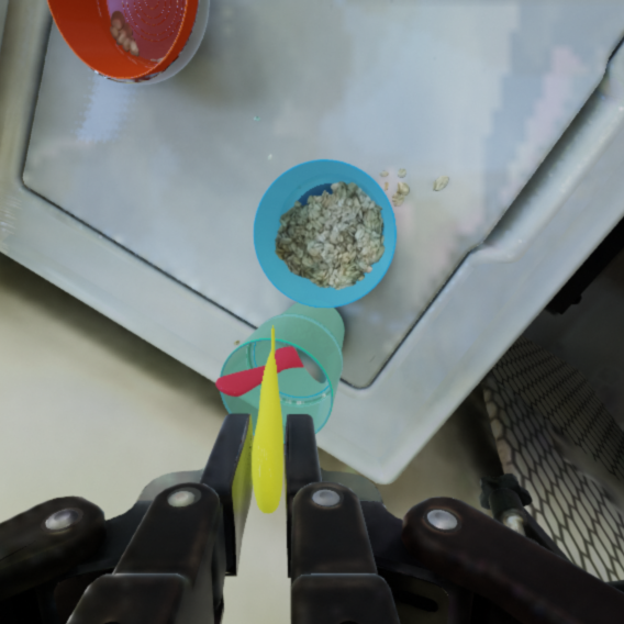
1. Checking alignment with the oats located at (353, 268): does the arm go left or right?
Right.
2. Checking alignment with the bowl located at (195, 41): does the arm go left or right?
Left.
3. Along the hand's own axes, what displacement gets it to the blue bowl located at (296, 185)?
Right 1.0 centimeters, then up 10.0 centimeters, then forward 29.3 centimeters.
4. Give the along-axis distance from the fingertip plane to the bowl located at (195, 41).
25.6 centimeters.
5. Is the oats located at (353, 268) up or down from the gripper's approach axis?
Up.
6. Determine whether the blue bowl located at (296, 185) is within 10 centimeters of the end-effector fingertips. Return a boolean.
False
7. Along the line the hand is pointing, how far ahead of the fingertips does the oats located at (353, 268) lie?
28.1 centimeters.
